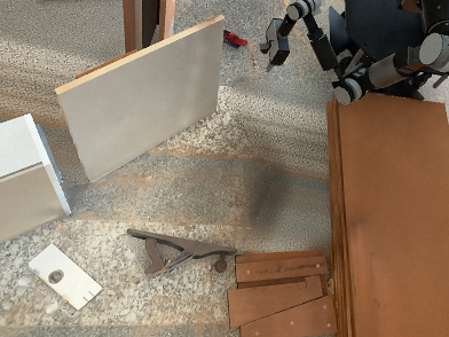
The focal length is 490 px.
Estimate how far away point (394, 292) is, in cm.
158.2
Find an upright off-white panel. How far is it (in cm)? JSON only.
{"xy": [157, 92], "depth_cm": 150.1}
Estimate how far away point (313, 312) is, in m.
1.560
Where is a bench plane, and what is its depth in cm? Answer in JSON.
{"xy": [183, 245], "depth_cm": 153.5}
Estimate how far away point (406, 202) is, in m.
1.751
